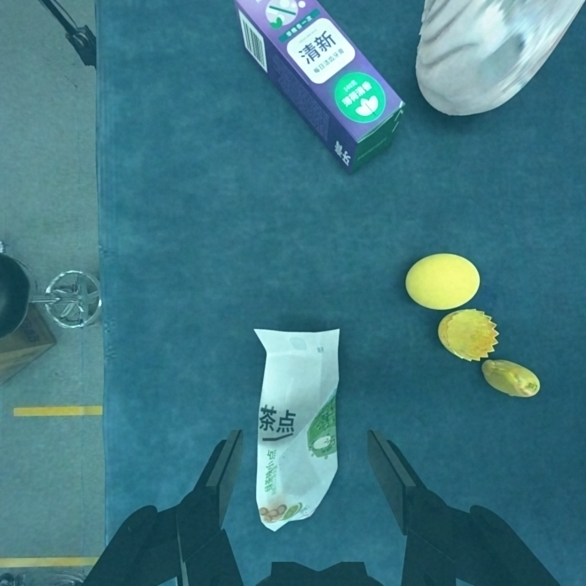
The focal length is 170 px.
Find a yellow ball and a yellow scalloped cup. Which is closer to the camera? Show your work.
Yellow ball: pixel (447, 287), depth ≈ 13.5 cm
Yellow scalloped cup: pixel (468, 330), depth ≈ 17.5 cm
Compare the depths: 13.5 < 17.5
Closer to the camera: yellow ball
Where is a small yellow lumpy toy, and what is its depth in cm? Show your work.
Position in the image: (513, 373)
Edges: (503, 391), (516, 364)
Apparent span = √((516 - 503)² + (391 - 364)²) = 30 px
Real span ≈ 2.9 cm
Distance = focal length × real span / apparent span = 170 × 2.9 / 30 = 16.4 cm
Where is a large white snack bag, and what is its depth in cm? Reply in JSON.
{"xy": [304, 432], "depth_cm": 14.5}
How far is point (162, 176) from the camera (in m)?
0.186
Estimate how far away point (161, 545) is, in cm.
6.3
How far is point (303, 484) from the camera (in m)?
0.146
